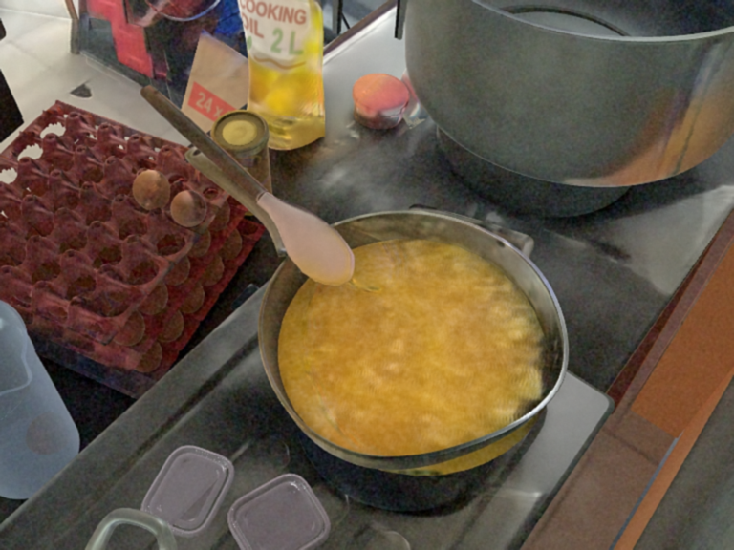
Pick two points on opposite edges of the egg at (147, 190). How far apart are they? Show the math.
Actual span ~ 4.2 cm
Endpoints: (133, 190), (169, 190)
Span in the image = 169 - 133 = 36 px
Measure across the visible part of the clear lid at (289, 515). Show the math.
Actual span ~ 8.3 cm
Endpoints: (238, 545), (318, 500)
Span in the image = sqrt((318 - 238)**2 + (545 - 500)**2) = 92 px
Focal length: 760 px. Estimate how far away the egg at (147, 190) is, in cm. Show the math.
Depth = focal length * actual span / span in the image = 760 * 4.2 / 36 = 88.7 cm
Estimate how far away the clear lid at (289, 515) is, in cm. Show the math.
Depth = focal length * actual span / span in the image = 760 * 8.3 / 92 = 68.6 cm
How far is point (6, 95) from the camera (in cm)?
105.8
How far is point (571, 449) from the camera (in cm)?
75.5
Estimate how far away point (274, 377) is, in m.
0.705
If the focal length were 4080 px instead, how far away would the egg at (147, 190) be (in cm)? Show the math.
Depth = focal length * actual span / span in the image = 4080 * 4.2 / 36 = 476.0 cm
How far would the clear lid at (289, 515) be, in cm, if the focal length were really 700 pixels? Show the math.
Depth = focal length * actual span / span in the image = 700 * 8.3 / 92 = 63.2 cm
